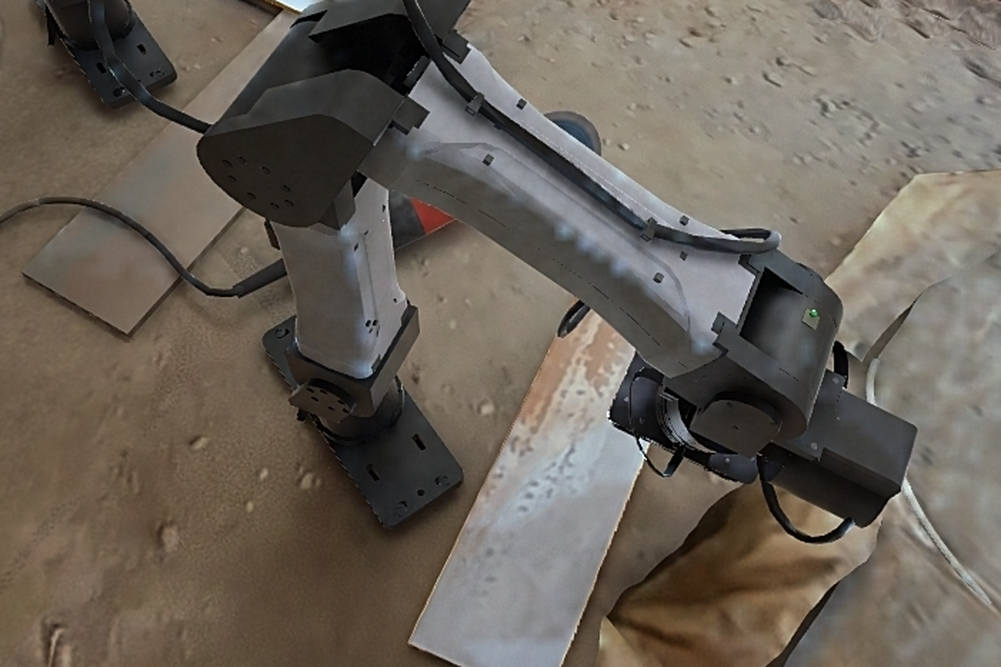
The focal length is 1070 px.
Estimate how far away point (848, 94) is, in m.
1.04
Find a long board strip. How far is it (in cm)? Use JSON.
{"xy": [96, 273], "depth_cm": 89.2}
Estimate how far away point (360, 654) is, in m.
0.74
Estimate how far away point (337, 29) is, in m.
0.48
